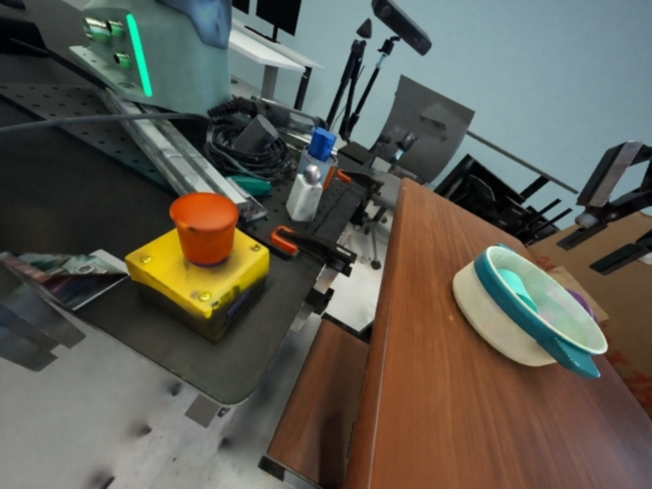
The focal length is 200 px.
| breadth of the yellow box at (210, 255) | 8.8 centimeters. |
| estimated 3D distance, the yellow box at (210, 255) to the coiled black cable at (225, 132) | 28.7 centimeters. |
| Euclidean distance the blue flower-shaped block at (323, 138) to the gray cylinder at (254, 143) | 11.1 centimeters. |
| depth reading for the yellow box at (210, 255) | 13.7 centimeters. |
